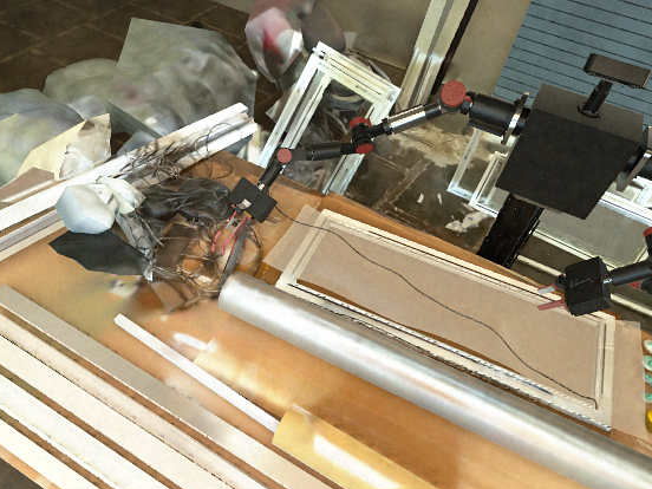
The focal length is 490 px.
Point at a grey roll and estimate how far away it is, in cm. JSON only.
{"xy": [564, 444], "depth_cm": 118.8}
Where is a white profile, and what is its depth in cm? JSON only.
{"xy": [39, 423], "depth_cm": 120.1}
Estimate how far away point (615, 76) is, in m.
1.252
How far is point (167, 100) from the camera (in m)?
2.967
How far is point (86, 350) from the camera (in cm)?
132.8
